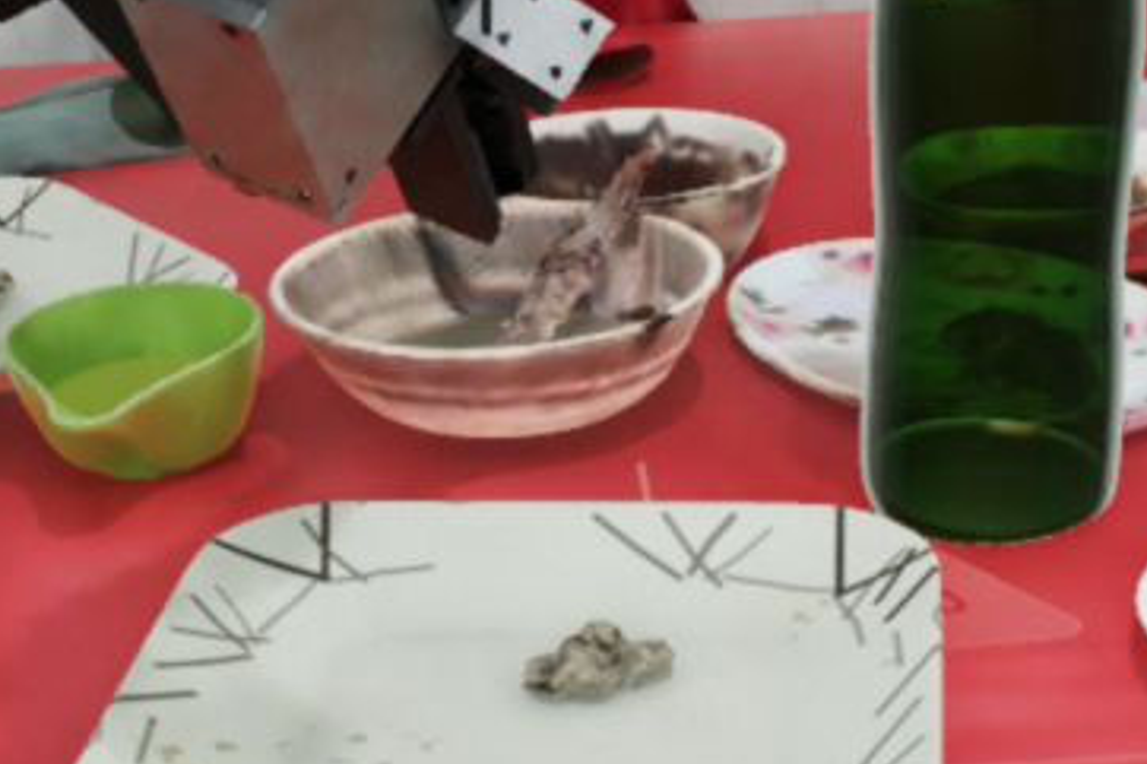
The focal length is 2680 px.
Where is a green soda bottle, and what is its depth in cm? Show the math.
Location: (964, 315)
Opposite edges: (871, 73), (1143, 84)
Span in pixels = √((1143 - 871)² + (84 - 73)²) = 272 px
Actual span ≈ 7.5 cm
Distance = focal length × actual span / span in pixels = 2680 × 7.5 / 272 = 73.9 cm
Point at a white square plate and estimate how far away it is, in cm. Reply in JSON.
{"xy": [419, 632], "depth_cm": 75.0}
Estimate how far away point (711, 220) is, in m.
0.974
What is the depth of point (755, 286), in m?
0.987
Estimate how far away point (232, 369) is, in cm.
85.8
